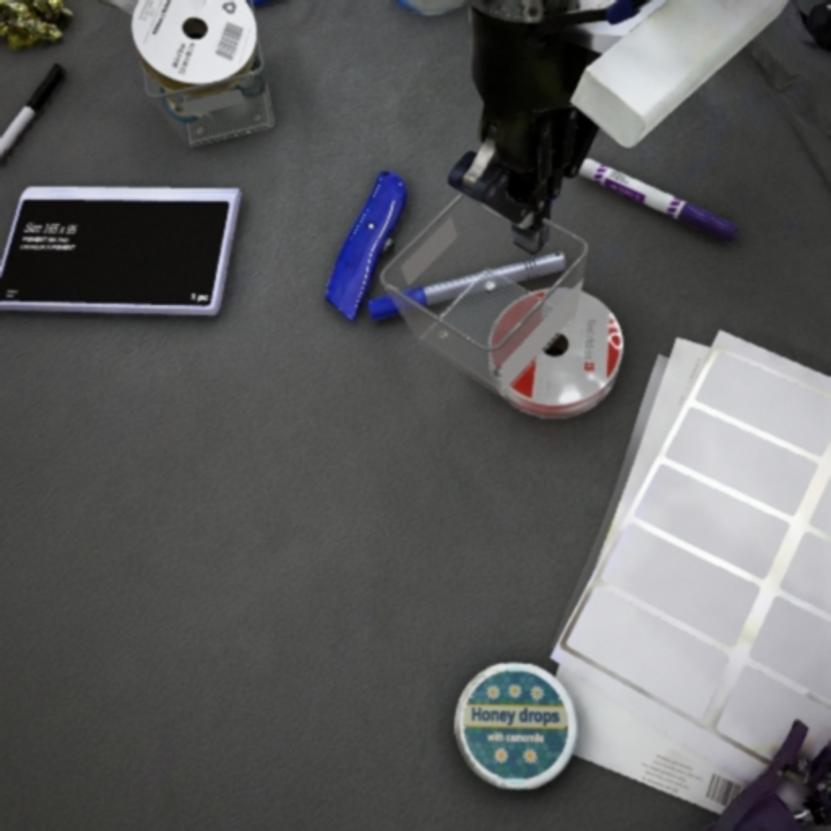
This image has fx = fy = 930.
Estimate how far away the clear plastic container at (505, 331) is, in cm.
62.0
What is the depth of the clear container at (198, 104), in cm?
75.9
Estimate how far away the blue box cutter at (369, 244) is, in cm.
78.7
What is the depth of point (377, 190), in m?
0.773
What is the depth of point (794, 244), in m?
0.726
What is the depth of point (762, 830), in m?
0.537
